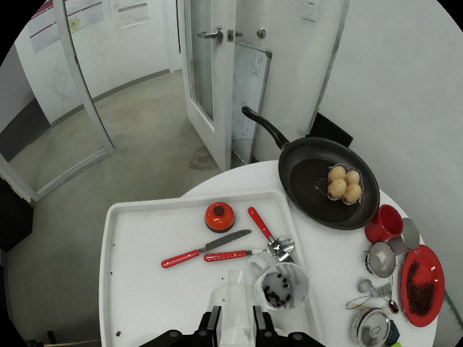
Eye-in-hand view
Is the gap between the fingertips and the red handled knife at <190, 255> smaller than 130 millimetres?
no

What's the left-right, up-down, front-back correction to get the jaws on the silver cookware at <373, 333> (millimeters)?
right: 282 millimetres, down: 193 millimetres, forward: 115 millimetres

So is the steel colander at <380, 255> closer to the fingertips, or the red-orange dome?
the red-orange dome

How much should the claw move across and up or down to aim at the egg carton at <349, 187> (millimeters)?
right: 271 millimetres, up: 132 millimetres

Left or right: where is the white mug at <270, 275> relative to the jaws?
right

Does the black frying pan at <302, 182> lie closer than 200 millimetres to the tips of the claw?
no

